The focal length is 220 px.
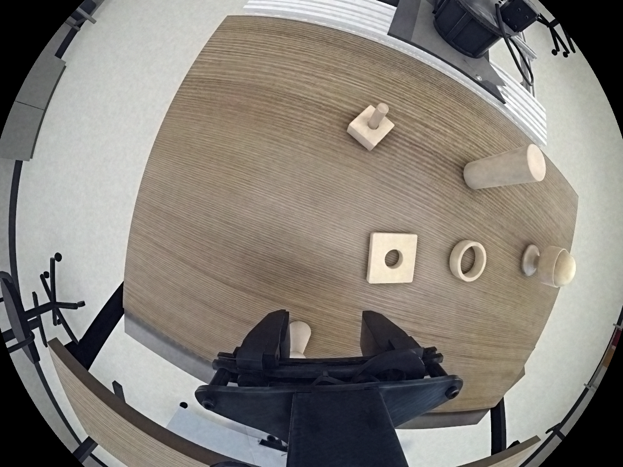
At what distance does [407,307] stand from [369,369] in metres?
0.16

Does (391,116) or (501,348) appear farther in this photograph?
(501,348)

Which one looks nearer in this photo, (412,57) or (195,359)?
(412,57)

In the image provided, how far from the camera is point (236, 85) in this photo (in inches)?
7.42

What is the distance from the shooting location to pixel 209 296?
20.8 cm

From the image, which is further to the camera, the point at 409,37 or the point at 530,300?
the point at 530,300

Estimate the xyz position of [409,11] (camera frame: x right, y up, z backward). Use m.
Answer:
(0.135, 0.306, -0.177)

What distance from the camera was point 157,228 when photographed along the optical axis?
0.665ft

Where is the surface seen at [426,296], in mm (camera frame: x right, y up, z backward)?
(119, -65, -204)

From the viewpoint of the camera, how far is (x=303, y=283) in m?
0.20

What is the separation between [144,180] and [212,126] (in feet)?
0.33

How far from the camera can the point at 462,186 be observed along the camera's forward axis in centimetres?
19.3

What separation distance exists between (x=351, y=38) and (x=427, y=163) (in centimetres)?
16.5

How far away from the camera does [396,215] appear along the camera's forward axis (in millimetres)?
198

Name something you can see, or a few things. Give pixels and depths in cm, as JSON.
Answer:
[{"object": "wooden ring", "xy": [455, 261], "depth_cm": 18.8}, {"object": "wooden cylinder", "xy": [507, 172], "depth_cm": 12.8}, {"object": "wooden ball", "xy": [559, 270], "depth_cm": 13.3}, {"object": "wooden egg cup", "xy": [530, 256], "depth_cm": 18.8}, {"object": "thin wooden peg", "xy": [382, 110], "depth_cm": 14.0}, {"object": "square wooden block", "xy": [405, 254], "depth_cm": 18.9}]

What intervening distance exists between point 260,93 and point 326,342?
10.22 inches

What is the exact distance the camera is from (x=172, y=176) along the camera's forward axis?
0.20 metres

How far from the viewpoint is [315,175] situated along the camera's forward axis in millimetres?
196
